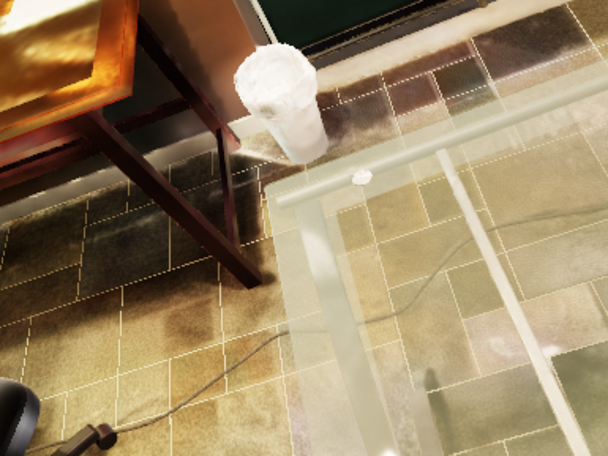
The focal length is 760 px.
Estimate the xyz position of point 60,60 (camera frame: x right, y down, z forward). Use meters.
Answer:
(-0.561, -0.389, 1.723)

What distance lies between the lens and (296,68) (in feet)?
7.395

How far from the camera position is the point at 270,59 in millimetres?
2255

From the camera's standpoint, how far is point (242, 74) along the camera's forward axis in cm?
223.2

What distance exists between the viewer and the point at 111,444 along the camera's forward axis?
1942mm

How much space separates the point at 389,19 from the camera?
2.649 metres

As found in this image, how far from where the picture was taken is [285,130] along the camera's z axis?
2.197 m

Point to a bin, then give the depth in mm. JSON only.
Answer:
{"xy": [286, 81], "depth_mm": 2310}

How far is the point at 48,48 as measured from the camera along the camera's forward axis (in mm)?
1783

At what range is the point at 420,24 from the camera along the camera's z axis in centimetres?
257.1
